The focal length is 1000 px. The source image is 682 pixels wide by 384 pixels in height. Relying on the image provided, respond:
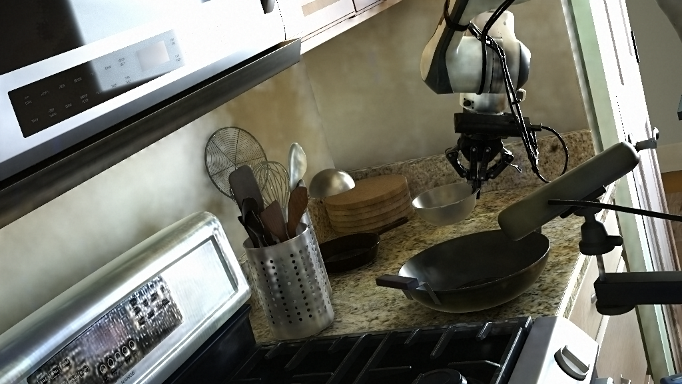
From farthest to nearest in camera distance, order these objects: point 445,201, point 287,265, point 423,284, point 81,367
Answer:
1. point 445,201
2. point 287,265
3. point 423,284
4. point 81,367

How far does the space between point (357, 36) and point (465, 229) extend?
0.540 m

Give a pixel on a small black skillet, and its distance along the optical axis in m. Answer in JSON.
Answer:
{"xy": [365, 245], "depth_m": 2.160}

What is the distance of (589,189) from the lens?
36.40 inches

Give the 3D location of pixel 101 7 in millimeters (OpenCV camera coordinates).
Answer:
(-256, -197, 1071)

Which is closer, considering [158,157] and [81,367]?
[81,367]

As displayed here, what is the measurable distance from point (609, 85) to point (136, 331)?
4.116 feet

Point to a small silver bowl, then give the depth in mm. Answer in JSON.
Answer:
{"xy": [434, 212], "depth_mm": 1857}

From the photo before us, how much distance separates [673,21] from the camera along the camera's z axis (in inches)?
50.36

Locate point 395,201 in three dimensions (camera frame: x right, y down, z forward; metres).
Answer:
(0.121, 0.022, 2.246)

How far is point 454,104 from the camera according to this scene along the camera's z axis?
229.6cm

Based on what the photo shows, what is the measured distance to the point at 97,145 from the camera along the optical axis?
105.7cm

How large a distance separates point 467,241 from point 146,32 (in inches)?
35.23

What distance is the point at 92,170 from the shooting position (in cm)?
105.8

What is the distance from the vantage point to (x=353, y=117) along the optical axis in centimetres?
240.2

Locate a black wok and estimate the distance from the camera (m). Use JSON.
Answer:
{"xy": [489, 279], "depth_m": 1.793}

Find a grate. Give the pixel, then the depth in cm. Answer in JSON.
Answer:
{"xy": [258, 352], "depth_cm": 172.4}

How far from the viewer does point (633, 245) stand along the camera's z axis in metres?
2.284

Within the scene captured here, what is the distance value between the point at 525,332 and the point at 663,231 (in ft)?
4.341

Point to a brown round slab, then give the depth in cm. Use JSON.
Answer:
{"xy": [369, 214], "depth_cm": 222.8}

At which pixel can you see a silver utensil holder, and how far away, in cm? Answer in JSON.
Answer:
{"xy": [291, 289], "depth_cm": 187.6}

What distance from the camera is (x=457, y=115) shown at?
1.771m
